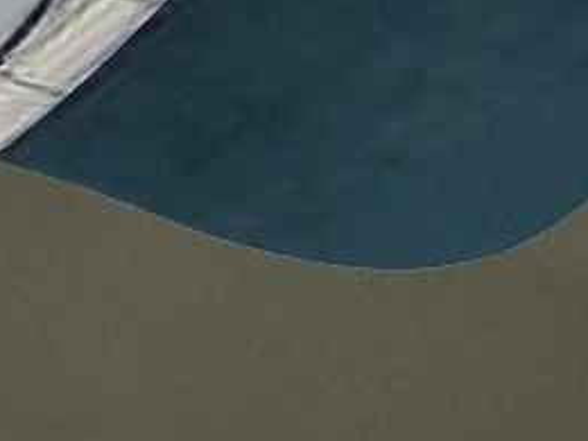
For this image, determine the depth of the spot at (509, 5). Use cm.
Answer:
36.7 cm
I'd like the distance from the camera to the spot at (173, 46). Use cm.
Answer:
37.8 cm
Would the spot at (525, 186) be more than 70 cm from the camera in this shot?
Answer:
no
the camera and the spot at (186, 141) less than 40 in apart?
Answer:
yes
